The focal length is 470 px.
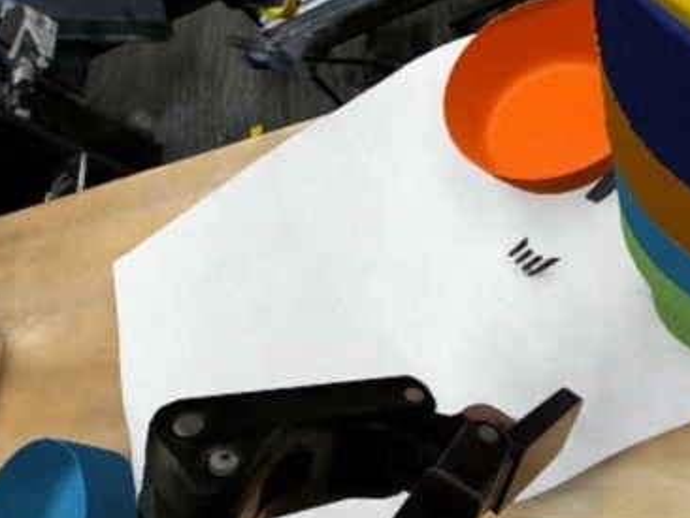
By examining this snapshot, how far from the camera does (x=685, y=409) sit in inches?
7.95

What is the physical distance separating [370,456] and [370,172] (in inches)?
9.76

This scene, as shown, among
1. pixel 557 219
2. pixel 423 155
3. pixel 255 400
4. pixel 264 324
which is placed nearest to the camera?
pixel 255 400

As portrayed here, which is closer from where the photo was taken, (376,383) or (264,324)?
(376,383)

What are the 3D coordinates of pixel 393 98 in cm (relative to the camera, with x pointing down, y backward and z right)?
(-12.2, -35.3, 3.9)

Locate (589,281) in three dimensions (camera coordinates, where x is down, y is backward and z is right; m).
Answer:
(0.013, -0.240, 0.136)

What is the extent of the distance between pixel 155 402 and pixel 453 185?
274 millimetres

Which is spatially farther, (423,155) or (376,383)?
(423,155)

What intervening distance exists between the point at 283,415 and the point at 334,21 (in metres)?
0.498

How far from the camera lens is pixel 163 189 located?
48.3 centimetres

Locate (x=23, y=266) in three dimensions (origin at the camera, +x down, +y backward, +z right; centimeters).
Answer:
(0.6, -57.0, -32.3)

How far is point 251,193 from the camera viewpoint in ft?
1.330

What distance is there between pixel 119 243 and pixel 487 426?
0.456m

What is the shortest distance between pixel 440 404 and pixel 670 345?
0.409 ft

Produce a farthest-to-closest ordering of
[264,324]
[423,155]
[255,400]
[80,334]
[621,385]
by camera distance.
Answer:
[80,334] → [264,324] → [423,155] → [621,385] → [255,400]

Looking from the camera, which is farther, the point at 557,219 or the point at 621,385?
the point at 557,219

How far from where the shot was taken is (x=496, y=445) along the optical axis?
101mm

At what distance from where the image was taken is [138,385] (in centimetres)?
40.8

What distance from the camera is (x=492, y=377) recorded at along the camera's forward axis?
250mm

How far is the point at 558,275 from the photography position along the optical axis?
0.250m

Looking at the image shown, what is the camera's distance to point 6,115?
1.424 metres

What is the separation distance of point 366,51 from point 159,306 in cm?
170.6

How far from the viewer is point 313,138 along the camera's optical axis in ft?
1.263
